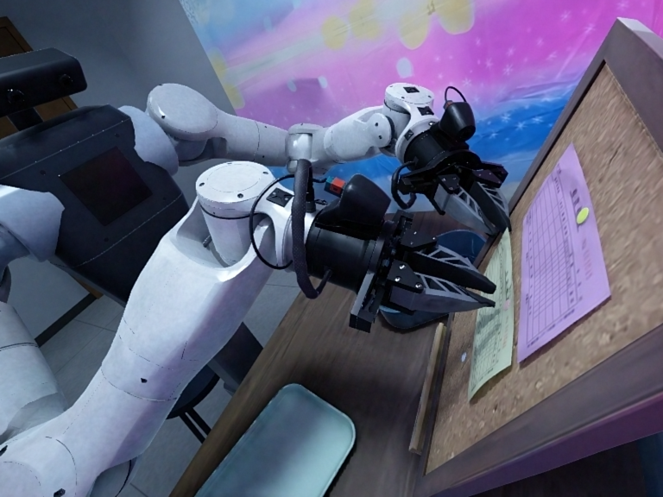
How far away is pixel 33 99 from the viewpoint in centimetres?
38.3

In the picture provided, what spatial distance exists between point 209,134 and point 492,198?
0.499m

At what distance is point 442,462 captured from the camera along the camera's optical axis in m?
0.313

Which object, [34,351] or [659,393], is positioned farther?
[34,351]

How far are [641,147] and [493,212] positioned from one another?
198 millimetres

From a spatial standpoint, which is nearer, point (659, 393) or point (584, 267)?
point (659, 393)

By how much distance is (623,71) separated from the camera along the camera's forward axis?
0.215 metres

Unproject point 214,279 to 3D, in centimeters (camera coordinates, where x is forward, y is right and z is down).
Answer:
(29.4, -10.8, 2.8)

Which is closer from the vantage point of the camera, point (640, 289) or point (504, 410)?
point (640, 289)

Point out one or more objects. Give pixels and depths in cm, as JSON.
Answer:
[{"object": "light green receipt", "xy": [488, 319], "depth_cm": 31.5}, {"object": "purple paper receipt", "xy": [558, 274], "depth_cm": 20.8}, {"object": "wooden easel stand", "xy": [422, 421], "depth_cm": 40.9}]

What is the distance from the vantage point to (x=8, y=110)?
366 mm

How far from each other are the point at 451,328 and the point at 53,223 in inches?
22.45

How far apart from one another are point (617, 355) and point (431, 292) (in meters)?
0.138

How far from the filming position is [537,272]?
24.2 centimetres

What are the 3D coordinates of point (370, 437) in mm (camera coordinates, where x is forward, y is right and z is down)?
(475, 59, 282)

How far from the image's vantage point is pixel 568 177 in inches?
9.63

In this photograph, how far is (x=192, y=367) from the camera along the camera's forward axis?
312 millimetres

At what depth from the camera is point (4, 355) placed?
32.4cm
